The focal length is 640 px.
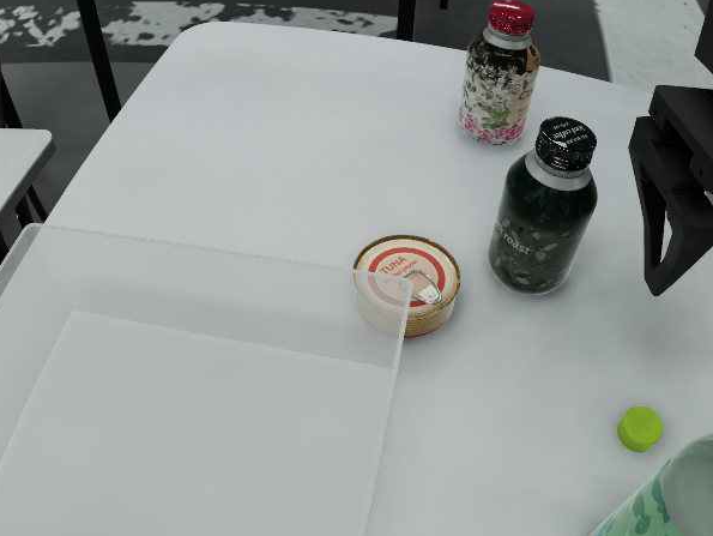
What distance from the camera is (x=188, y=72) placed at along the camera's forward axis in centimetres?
66.8

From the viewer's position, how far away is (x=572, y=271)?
0.49 metres

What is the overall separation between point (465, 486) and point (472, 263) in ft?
0.60

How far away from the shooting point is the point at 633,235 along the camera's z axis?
20.30 inches

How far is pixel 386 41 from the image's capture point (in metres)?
0.71

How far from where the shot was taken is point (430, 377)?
0.42m

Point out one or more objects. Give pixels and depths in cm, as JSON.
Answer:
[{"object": "red capped bottle", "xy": [487, 83], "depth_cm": 53.2}, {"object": "dark bottle", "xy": [532, 202], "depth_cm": 40.2}]

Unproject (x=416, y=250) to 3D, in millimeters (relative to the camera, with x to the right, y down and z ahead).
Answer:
(44, -13, 462)

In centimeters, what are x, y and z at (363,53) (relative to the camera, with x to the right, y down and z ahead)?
(0.7, -24.3, 69.2)

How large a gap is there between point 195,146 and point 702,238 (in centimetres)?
46.3

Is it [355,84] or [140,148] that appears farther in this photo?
[355,84]

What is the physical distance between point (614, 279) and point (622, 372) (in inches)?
3.46

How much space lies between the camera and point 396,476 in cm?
37.6

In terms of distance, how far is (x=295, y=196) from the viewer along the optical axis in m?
0.54

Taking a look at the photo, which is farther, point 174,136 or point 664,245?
point 174,136

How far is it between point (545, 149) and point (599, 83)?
0.36m

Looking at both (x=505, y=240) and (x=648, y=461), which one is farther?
(x=505, y=240)

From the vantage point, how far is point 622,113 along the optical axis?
0.64 metres
